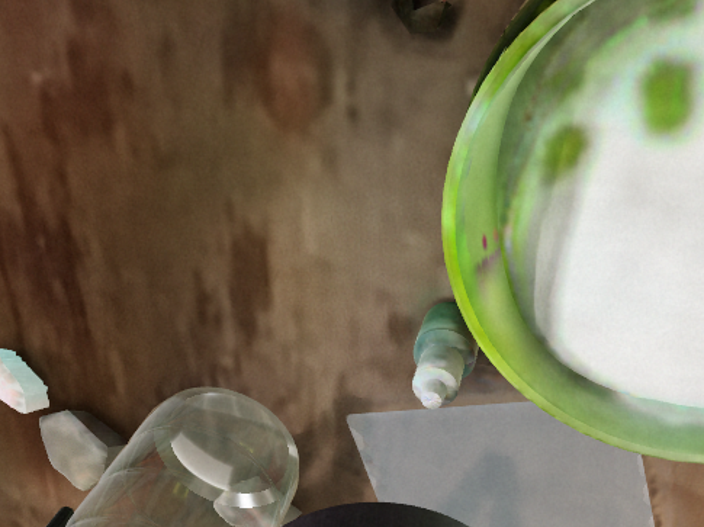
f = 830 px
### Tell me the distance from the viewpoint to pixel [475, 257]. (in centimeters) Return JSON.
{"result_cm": 25.6}

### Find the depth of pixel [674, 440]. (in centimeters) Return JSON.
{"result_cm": 25.8}

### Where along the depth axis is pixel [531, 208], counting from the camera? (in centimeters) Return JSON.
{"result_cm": 27.3}

